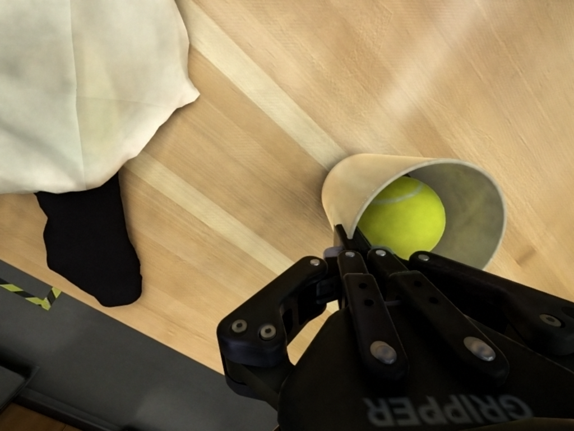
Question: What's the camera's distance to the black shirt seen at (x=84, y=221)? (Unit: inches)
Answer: 8.7 in.

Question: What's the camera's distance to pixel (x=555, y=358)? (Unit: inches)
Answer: 3.0 in.

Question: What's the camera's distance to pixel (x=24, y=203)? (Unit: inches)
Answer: 9.9 in.

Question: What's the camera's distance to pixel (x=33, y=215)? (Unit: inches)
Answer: 10.1 in.

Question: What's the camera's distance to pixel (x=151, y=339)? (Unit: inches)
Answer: 62.4 in.

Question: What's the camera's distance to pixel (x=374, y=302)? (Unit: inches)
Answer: 3.3 in.

